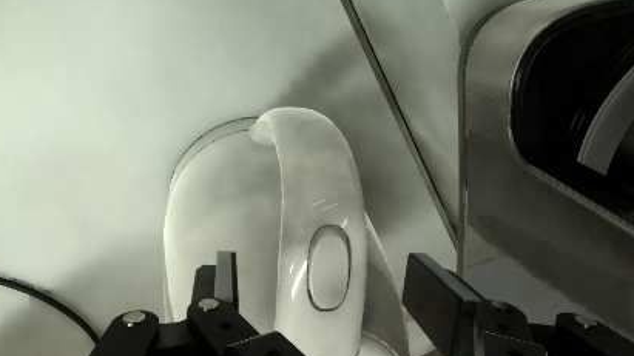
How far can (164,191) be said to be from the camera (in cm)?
37.9

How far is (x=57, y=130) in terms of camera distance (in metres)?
0.335

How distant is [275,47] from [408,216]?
0.694 ft

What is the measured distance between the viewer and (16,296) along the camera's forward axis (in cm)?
38.6

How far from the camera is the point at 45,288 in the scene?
390mm

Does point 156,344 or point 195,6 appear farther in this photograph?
point 195,6

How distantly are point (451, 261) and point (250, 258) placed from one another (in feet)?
1.072

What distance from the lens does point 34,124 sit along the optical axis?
329 millimetres

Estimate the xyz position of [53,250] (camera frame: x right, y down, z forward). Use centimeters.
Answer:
(-24.7, 6.8, 37.6)

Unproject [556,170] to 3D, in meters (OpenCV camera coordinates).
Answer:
(0.098, -0.003, 0.203)

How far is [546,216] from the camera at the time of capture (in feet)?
0.678

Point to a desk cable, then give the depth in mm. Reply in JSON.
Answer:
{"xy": [40, 296], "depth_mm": 385}

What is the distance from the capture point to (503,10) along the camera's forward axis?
23.2 centimetres

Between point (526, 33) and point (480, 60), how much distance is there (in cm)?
2.6

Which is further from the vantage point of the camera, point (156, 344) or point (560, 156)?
point (560, 156)

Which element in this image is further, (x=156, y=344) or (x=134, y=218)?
(x=134, y=218)

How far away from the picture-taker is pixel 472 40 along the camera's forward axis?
9.37 inches

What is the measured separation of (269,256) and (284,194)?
0.048 metres
